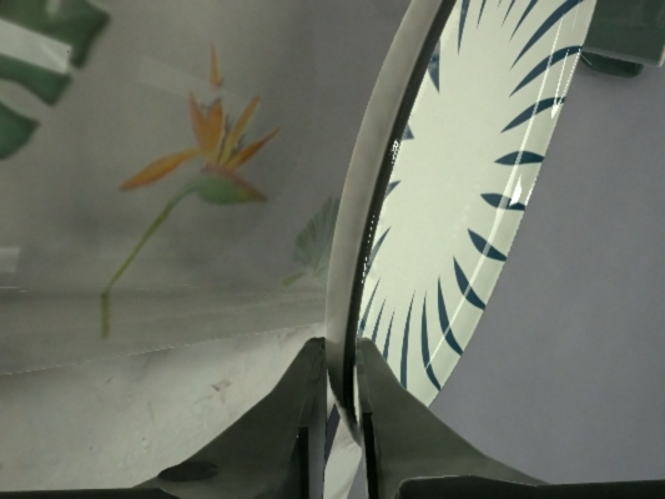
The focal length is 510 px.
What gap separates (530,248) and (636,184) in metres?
0.100

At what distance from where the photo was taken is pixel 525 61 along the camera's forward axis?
21.8cm

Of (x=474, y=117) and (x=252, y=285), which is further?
(x=252, y=285)

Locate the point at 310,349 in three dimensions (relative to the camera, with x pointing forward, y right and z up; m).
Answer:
(0.131, -0.006, -0.026)

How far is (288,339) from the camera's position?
11.10 inches

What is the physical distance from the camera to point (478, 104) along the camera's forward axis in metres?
0.190

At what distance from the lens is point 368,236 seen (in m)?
0.101

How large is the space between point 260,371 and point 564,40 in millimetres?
217

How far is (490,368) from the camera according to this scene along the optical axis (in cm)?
46.6

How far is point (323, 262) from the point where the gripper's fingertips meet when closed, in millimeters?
137

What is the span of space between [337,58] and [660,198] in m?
0.334

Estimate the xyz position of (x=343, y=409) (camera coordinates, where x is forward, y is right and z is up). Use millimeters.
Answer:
(130, 3, -41)

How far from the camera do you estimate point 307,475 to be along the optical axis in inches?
3.45

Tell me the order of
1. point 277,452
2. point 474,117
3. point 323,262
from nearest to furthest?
point 277,452, point 474,117, point 323,262

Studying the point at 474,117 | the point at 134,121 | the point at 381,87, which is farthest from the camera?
the point at 474,117

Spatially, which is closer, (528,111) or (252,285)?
(252,285)

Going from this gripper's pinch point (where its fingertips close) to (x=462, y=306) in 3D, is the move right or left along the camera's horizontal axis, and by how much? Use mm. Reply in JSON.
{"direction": "right", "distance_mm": 64}

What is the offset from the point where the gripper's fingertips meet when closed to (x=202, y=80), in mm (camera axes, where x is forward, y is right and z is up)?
(25, -43, 75)

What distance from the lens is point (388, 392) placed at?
10.0cm

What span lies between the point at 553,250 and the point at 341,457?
257 millimetres

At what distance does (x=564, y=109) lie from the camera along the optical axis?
1.487 ft

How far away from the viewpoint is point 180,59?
0.153m

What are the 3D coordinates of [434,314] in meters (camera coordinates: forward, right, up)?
(0.237, 0.048, -0.030)

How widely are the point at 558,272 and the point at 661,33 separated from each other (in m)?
0.200

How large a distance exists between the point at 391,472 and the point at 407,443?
12mm

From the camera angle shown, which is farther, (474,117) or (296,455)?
(474,117)

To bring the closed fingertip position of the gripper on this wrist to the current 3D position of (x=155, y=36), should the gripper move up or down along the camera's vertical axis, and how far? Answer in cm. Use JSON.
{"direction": "up", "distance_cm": 8.1}
